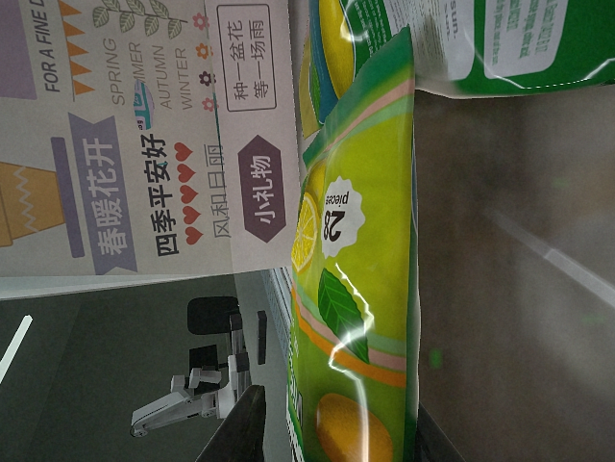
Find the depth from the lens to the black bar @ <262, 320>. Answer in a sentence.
That's 408 mm.

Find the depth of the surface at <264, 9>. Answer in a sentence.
It's roughly 208 mm from the lens.

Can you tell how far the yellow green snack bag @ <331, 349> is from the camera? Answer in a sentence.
The yellow green snack bag @ <331, 349> sits about 76 mm away.

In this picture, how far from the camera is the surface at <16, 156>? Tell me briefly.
Maybe 158 mm.

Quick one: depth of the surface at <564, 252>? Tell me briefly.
65 mm from the camera.

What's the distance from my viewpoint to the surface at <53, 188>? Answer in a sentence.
It's 169 mm away.

